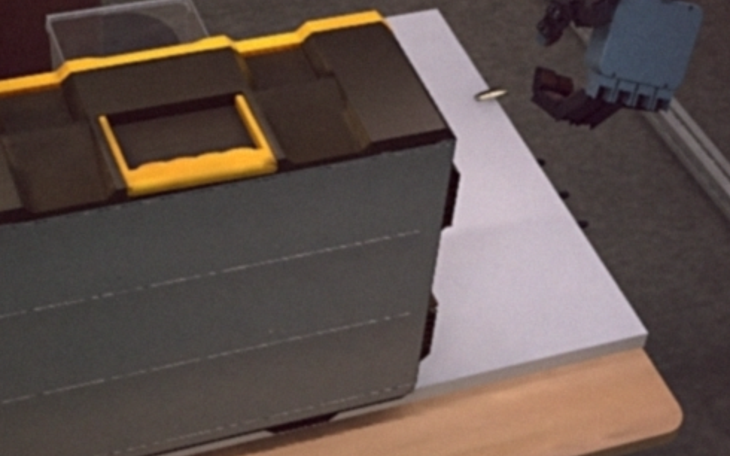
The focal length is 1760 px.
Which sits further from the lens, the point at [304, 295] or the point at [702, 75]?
The point at [702, 75].
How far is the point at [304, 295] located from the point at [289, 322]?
0.03 m.
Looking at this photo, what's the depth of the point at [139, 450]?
1.44 m.
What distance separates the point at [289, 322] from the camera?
1.39 m.
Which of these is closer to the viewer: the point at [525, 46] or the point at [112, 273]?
The point at [112, 273].
